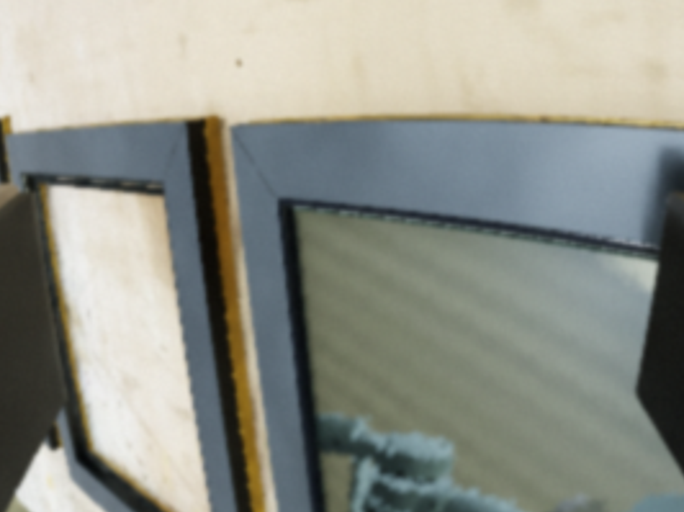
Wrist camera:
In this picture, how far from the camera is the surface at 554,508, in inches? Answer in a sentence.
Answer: As far as I can tell, the surface at 554,508 is 6.5 inches from the camera.
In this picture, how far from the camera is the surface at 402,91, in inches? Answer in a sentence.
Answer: As far as I can tell, the surface at 402,91 is 7.5 inches from the camera.
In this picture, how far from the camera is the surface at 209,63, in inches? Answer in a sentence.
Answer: As far as I can tell, the surface at 209,63 is 10.1 inches from the camera.
